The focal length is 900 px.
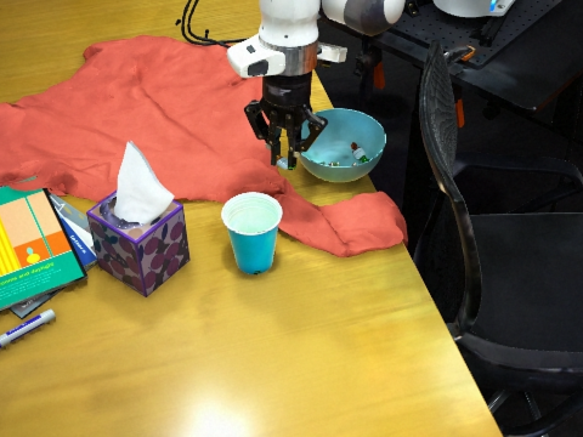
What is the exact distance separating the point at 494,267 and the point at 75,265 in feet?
2.833

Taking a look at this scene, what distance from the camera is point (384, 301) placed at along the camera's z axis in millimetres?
1461

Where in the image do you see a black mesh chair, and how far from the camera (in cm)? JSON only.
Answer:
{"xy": [531, 278], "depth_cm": 185.2}

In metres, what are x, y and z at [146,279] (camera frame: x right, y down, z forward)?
(-0.232, 0.098, 1.448)

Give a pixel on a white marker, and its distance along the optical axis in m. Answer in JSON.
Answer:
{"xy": [15, 331], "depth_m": 1.403}

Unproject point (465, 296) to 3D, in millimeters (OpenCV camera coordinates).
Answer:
(301, 135, 1561)

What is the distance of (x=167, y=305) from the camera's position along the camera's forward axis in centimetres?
146.0

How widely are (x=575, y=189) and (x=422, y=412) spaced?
0.851 m

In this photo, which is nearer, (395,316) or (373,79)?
(395,316)

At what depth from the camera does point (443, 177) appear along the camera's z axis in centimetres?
141.6

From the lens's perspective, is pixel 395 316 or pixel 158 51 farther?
pixel 158 51

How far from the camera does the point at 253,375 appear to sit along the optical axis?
1.360 meters

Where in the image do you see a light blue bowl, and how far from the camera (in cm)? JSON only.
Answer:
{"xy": [372, 137], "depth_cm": 170.8}

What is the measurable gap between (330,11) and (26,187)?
26.33 inches

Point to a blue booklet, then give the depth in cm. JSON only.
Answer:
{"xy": [85, 253], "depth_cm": 152.9}

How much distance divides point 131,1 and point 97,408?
44.54 inches

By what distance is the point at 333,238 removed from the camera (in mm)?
1538

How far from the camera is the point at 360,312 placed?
1.445 metres

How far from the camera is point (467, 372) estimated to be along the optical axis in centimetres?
136.0

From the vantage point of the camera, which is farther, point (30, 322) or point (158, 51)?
point (158, 51)

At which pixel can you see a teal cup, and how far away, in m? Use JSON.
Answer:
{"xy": [243, 215], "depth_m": 1.498}

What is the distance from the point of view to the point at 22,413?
1.316 m

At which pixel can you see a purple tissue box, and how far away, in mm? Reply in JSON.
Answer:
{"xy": [146, 261], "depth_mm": 1425}
